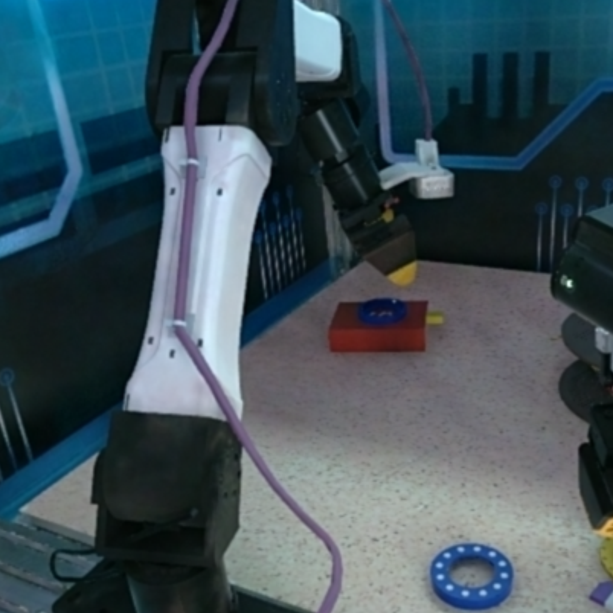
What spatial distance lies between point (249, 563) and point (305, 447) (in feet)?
0.54

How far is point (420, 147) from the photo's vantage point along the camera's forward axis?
0.85 m

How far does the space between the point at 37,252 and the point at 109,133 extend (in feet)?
0.50

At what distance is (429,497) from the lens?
2.120 feet

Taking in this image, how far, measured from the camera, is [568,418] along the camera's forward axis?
73.7 cm

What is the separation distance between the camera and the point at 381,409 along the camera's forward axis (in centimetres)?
79.2

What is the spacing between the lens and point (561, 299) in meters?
0.48

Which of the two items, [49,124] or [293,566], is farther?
[49,124]

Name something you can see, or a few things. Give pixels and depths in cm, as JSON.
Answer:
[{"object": "gold medal", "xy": [612, 561], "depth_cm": 54.2}, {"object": "red case", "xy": [348, 328], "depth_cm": 91.4}, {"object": "bezel", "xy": [378, 305], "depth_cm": 96.3}]

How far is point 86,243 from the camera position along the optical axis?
0.82m

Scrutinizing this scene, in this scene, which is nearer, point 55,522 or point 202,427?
point 202,427

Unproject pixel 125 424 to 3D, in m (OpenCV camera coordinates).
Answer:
(-0.111, 0.073, 0.480)

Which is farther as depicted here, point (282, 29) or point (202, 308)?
point (282, 29)

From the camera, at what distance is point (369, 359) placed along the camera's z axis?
0.90 meters

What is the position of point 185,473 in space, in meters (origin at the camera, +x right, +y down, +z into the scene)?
(-0.072, 0.100, 0.460)

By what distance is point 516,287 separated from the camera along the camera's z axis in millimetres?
1057

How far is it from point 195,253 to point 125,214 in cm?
38.7

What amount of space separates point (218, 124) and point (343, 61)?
26.2 centimetres
